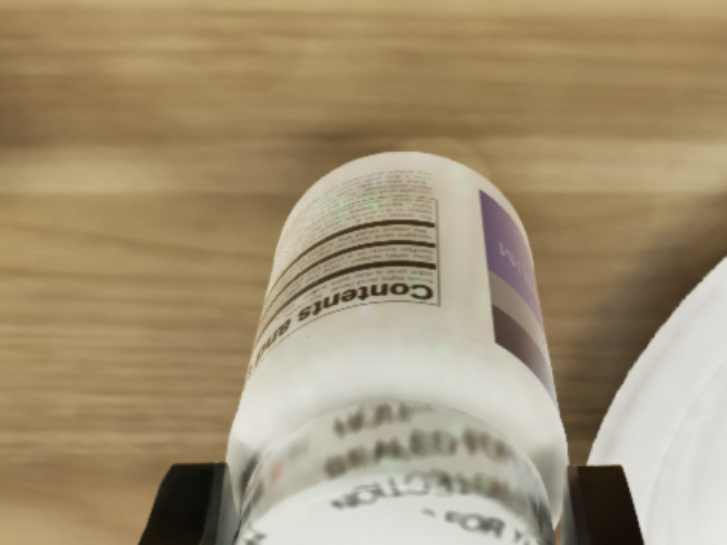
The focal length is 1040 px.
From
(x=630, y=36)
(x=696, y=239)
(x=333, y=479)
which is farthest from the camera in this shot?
(x=696, y=239)

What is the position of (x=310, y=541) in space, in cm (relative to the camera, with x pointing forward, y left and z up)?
(11.4, 0.6, -2.9)

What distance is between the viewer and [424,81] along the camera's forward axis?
204 millimetres

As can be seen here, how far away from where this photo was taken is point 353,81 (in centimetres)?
20.6

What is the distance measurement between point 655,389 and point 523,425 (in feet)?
0.294

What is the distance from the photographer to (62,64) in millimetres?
208

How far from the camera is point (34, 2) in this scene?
20.3cm

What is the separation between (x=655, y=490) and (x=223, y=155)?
0.390ft

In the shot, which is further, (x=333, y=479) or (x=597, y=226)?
(x=597, y=226)

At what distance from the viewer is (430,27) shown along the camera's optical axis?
19.9 centimetres

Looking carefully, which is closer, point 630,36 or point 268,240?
point 630,36

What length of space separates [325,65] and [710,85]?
7.6cm

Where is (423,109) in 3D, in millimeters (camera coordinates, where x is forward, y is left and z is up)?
(207, -12, 33)

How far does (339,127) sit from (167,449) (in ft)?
0.313

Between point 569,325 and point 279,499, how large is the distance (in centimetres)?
12.9

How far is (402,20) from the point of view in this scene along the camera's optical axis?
19.9cm

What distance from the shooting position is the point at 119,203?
0.223 metres

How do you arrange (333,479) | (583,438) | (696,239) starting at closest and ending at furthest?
(333,479), (696,239), (583,438)

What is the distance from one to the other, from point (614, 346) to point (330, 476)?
134mm

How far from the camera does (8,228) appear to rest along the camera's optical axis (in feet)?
0.747

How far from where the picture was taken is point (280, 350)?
137 mm

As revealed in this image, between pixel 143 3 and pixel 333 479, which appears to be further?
pixel 143 3

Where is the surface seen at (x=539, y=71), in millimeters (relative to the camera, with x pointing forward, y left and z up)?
(202, -34, 39)
